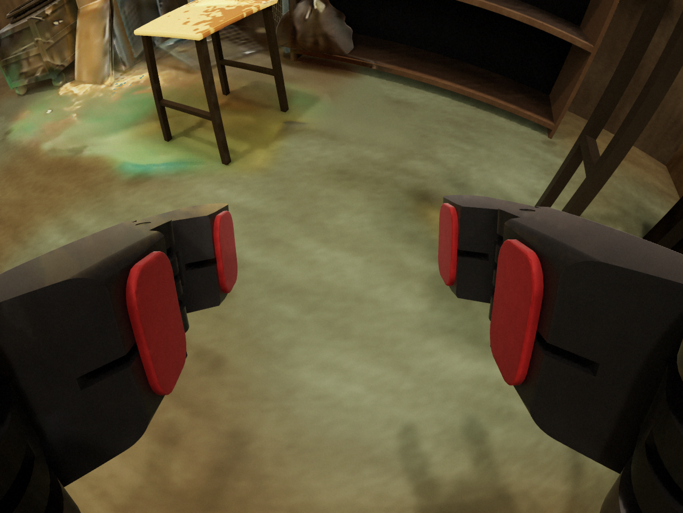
Q: Work out how far the tall tan block at [103, 8] is from the camera's viewpoint. [centimeters] Round it.
A: 114 centimetres
Q: Next: depth of the dark sack at [316, 26] minus depth of the stool at [201, 25]. [centimeters] Round it.
A: 57 centimetres
Q: What's the depth to the point at [677, 209]? [centimeters] Round it.
A: 85 centimetres
Q: what depth is the point at [17, 434] at
[centimeters] Round it.
A: 3 centimetres
Q: The point at [246, 64] vs the point at [191, 291]: is the first one nearer the camera? Return a boolean.
A: false
